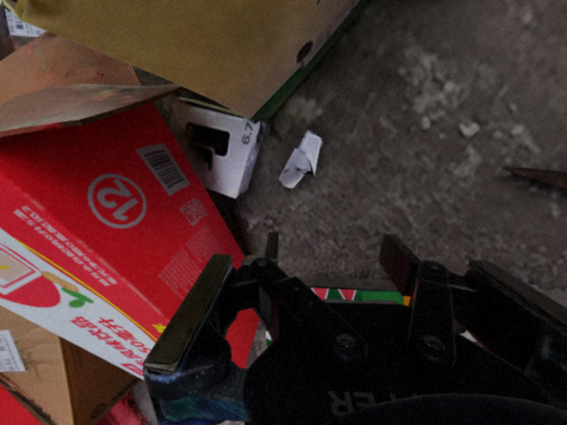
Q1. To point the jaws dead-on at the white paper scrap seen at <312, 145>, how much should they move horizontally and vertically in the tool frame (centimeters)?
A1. It's 0.3 centimeters right and 5.1 centimeters up in the gripper's frame.

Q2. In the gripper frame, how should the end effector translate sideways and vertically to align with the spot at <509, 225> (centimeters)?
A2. Aligning the claw with the spot at <509, 225> in the gripper frame takes 23.8 centimeters right and 3.7 centimeters down.

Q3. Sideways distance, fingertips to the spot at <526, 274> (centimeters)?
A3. Best guess: 26.3 centimeters right.

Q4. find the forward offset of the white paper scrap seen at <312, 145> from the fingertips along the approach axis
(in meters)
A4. The white paper scrap seen at <312, 145>: 0.158 meters.

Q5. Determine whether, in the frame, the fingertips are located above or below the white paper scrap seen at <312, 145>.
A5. The fingertips appear below the white paper scrap seen at <312, 145> in the frame.

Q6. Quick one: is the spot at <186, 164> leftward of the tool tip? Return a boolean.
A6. True

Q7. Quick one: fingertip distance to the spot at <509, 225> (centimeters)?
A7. I estimate 26.9 centimeters.

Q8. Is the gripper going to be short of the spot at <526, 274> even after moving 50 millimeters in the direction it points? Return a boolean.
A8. True

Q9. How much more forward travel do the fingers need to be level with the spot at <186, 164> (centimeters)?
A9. 12.6 centimeters along the approach axis.

